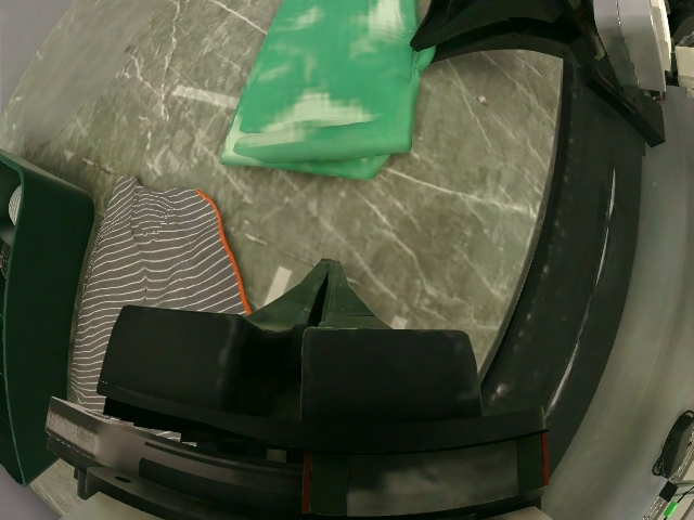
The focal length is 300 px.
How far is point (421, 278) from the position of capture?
0.196 metres

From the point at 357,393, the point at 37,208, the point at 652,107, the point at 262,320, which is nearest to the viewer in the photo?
the point at 357,393

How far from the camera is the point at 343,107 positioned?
0.600ft

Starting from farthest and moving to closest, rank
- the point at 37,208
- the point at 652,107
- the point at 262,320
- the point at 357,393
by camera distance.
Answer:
1. the point at 652,107
2. the point at 37,208
3. the point at 262,320
4. the point at 357,393

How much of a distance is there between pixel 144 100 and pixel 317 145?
176 millimetres

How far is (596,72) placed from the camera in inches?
6.90

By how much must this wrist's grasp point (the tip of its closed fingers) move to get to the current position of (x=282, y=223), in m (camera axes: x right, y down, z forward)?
(-0.035, -0.024, 0.052)

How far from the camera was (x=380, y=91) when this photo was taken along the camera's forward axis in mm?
184

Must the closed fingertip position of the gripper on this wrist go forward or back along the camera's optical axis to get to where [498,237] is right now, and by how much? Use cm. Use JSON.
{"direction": "forward", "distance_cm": 5.4}

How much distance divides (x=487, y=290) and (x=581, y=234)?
4.14 inches

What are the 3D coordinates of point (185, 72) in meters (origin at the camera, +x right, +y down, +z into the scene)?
(-0.140, -0.164, 0.200)

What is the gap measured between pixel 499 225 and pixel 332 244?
4.76 inches

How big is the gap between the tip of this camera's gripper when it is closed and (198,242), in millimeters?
106

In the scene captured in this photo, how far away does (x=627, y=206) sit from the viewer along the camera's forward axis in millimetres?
199

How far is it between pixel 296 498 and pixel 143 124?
0.918 ft

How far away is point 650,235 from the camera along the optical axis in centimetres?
20.1

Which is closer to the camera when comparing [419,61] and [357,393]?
[357,393]

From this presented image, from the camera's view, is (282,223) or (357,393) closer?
(357,393)

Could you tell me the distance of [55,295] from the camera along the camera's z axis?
0.526ft

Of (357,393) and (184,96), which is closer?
(357,393)

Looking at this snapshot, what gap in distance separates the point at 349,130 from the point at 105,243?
0.687 feet

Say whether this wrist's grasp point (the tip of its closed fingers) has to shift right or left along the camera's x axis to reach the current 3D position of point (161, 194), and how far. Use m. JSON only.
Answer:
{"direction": "left", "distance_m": 0.131}

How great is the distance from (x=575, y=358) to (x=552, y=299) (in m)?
0.061

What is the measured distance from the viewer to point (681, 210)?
203 mm

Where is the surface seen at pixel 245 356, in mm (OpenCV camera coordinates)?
(-13, 13, 36)

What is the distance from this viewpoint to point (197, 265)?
190 millimetres

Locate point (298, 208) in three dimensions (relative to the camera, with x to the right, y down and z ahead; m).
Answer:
(-0.032, -0.034, 0.197)
